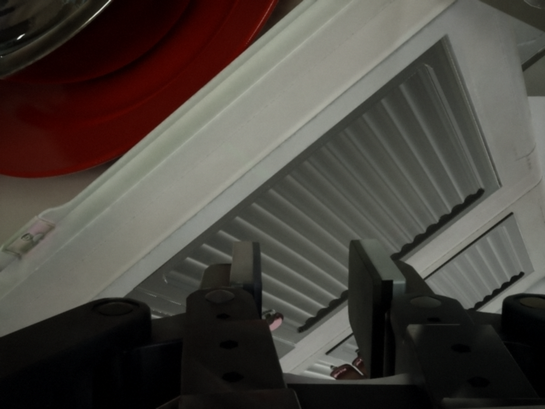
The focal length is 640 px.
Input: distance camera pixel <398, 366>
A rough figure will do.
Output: approx. 0.10 m
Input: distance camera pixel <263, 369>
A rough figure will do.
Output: approx. 0.08 m
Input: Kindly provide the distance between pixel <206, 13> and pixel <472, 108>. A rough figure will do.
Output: approx. 0.16 m
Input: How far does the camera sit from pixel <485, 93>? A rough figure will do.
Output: approx. 0.36 m
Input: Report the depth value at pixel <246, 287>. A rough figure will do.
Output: approx. 0.12 m
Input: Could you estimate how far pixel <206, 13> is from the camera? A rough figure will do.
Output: approx. 0.34 m
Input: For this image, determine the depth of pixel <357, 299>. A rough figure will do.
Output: approx. 0.14 m
